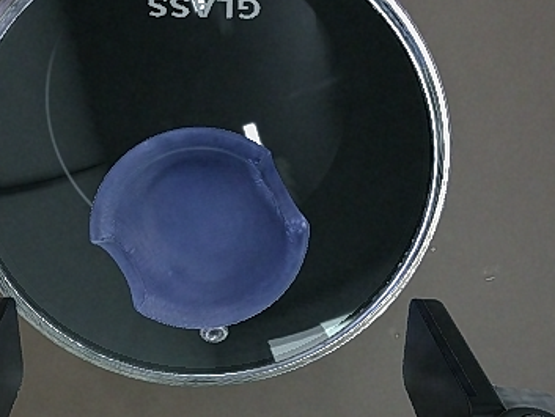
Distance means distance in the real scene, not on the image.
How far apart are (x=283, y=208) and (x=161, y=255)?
4.1cm

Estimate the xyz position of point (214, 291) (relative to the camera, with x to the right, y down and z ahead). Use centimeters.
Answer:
(-1.9, 2.5, 20.4)

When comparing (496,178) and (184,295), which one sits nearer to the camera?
(184,295)

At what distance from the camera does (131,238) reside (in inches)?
7.74

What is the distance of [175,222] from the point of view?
0.200 metres

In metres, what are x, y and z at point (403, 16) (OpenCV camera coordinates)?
(0.040, -0.061, 0.217)

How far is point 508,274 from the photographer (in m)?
0.360

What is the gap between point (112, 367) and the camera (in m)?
0.257

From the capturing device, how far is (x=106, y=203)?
0.182m

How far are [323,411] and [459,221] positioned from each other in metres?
0.130

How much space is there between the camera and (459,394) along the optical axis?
0.122m

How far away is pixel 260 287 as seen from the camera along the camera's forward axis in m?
0.200

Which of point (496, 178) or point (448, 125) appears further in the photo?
point (496, 178)

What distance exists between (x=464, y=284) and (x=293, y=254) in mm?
190

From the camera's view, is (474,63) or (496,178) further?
(496,178)

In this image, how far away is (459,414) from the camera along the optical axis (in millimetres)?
122

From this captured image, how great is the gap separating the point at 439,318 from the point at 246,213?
76 mm

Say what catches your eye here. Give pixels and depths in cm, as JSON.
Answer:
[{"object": "clear glass lid", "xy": [194, 123], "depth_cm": 20.6}]
